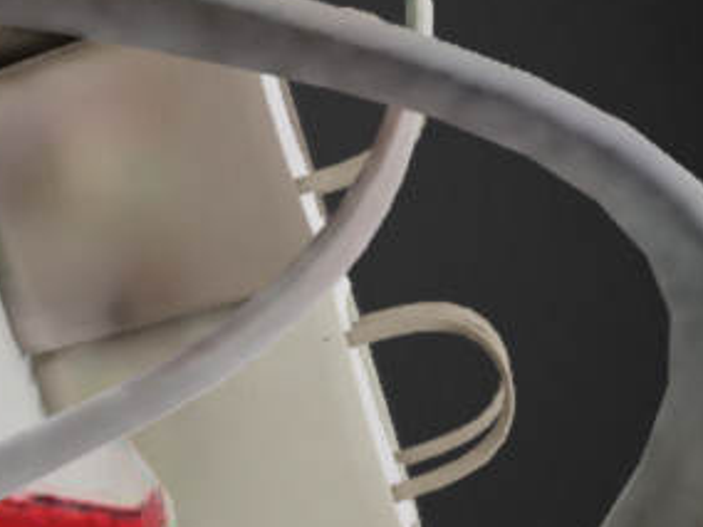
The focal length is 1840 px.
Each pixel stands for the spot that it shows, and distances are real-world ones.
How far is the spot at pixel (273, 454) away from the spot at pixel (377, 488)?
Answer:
approximately 0.3 feet
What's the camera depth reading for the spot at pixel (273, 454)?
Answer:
approximately 5.6 feet
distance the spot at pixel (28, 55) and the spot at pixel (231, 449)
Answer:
approximately 1.4 feet
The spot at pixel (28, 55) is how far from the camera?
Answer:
approximately 5.9 feet
